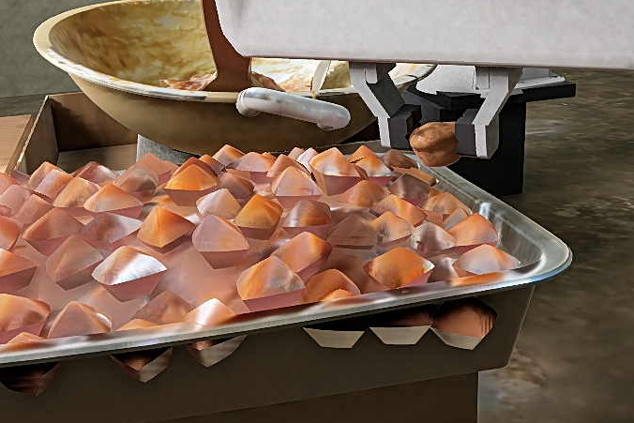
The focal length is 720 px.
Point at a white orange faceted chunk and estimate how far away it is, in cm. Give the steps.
Position in the image: (118, 271)
Edges: (110, 255), (151, 292)
Apparent size = √((151 - 110)² + (292 - 255)²) = 55 px
True size ≈ 2.3 cm
Distance from the camera = focal length · true size / apparent size = 720 · 2.3 / 55 = 30.1 cm
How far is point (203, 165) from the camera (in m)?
0.421
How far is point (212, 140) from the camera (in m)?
0.596
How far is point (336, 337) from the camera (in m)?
0.281
